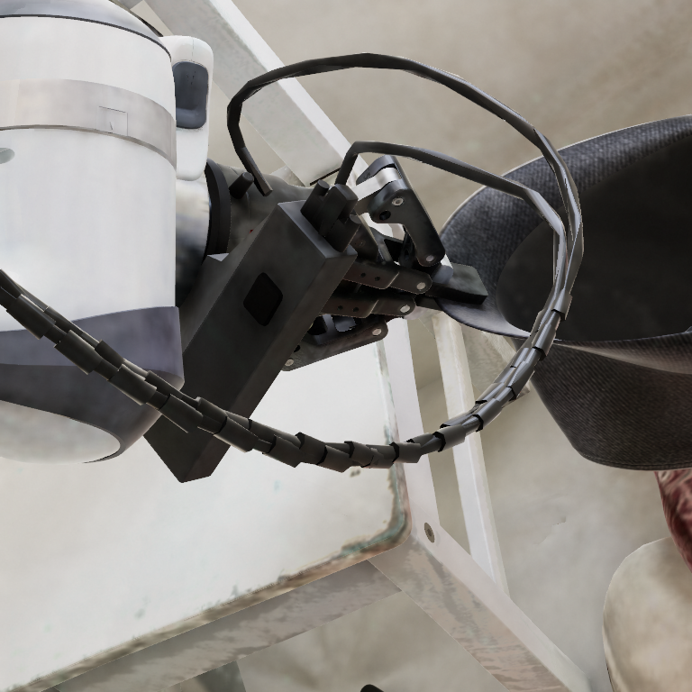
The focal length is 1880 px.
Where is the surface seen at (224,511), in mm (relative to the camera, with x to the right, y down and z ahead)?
(-65, 89, 1007)

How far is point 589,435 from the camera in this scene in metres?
0.971

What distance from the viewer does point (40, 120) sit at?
692mm

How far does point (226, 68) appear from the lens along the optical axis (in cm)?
103.7

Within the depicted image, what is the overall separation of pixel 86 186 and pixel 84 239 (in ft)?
0.067

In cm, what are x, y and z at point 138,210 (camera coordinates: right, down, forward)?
(-7.8, -5.1, 70.3)

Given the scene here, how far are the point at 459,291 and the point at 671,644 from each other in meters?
0.245

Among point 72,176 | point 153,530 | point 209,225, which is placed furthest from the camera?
point 153,530

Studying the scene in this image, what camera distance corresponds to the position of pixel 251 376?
0.801 meters

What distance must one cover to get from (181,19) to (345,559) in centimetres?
30.3

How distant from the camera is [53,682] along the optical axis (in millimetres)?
1015

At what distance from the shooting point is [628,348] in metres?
0.867

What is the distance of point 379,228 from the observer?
3.694 ft

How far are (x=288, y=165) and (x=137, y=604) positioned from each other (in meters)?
0.275

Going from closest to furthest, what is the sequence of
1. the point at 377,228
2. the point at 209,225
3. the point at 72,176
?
the point at 72,176 → the point at 209,225 → the point at 377,228

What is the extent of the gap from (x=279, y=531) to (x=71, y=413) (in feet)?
1.034

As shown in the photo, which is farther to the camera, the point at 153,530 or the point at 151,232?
the point at 153,530

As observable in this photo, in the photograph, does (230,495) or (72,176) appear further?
(230,495)

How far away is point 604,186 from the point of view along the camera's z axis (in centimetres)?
101.8

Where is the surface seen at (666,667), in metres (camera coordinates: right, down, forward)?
(0.177, 0.178, 1.039)

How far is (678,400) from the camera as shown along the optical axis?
3.049 feet

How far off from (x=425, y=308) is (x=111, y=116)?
289 mm

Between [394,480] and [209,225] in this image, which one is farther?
[394,480]
